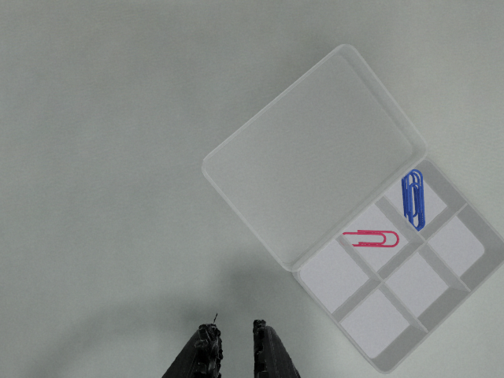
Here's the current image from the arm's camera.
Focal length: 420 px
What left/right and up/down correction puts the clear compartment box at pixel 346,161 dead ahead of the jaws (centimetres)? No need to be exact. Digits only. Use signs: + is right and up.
(5, 1)

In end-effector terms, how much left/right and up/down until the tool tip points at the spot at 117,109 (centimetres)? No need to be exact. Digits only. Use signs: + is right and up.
(-6, 3)

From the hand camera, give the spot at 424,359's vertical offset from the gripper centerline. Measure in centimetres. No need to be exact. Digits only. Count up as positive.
-7

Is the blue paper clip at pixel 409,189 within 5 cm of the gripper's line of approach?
no

